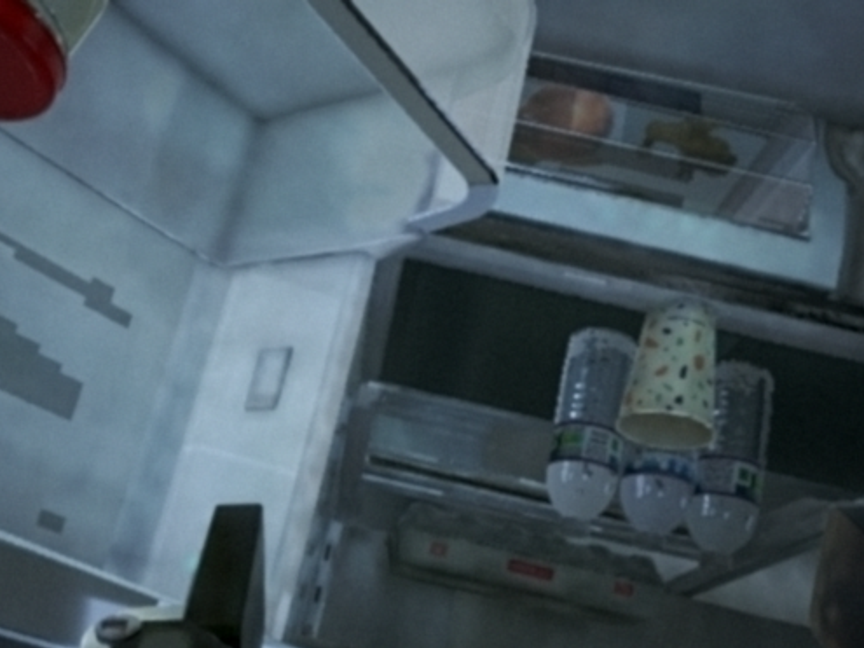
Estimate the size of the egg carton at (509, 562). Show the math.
Physical size ~ 28.3 cm
Edge pixels: (387, 534), (663, 598)
Apparent size = sqrt((663 - 387)**2 + (598 - 534)**2) = 283 px
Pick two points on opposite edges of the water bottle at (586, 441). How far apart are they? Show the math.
Physical size ~ 18.1 cm
Edge pixels: (575, 518), (604, 328)
Apparent size = sqrt((604 - 575)**2 + (518 - 328)**2) = 192 px
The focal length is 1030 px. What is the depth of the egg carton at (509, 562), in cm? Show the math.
Depth = focal length * physical size / apparent size = 1030 * 28.3 / 283 = 103.0 cm
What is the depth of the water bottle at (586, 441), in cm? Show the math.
Depth = focal length * physical size / apparent size = 1030 * 18.1 / 192 = 97.1 cm
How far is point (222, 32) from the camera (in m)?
0.51
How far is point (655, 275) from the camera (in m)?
0.88
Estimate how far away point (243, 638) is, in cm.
12.2
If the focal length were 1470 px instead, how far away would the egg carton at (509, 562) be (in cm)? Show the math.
Depth = focal length * physical size / apparent size = 1470 * 28.3 / 283 = 147.0 cm
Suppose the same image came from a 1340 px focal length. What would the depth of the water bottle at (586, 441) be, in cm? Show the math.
Depth = focal length * physical size / apparent size = 1340 * 18.1 / 192 = 126.3 cm
